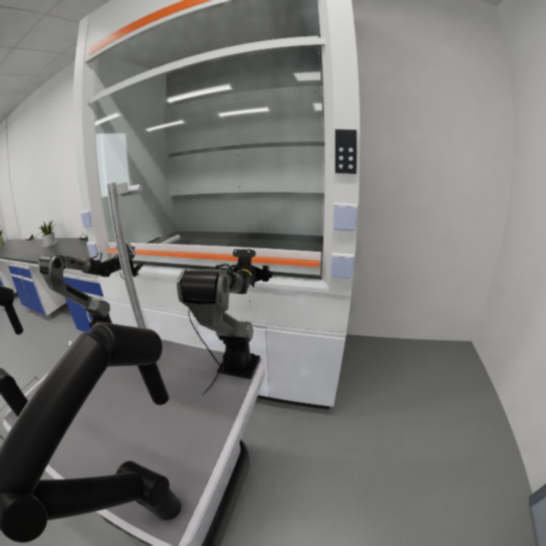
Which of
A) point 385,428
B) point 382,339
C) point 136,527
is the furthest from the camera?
point 382,339

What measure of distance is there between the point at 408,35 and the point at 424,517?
9.109 feet

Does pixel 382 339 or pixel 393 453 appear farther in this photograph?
pixel 382 339

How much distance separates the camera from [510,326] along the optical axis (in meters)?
1.307

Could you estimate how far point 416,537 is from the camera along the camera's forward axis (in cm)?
63.7

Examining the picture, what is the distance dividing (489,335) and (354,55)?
2.094 metres

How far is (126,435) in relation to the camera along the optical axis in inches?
21.11

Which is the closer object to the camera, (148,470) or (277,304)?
(148,470)

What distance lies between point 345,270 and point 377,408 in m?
1.010

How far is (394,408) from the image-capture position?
4.588ft

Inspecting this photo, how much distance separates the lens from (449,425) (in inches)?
46.81

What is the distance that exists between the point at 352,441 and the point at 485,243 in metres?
1.659

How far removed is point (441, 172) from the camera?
147.2 centimetres

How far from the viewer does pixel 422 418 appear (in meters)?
1.284

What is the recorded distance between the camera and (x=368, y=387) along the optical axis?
1587mm

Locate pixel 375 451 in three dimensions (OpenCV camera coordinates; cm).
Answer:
(55.3, 96.1, 114.0)

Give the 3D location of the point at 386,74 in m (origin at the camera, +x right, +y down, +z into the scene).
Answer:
(0.742, -1.302, 1.305)
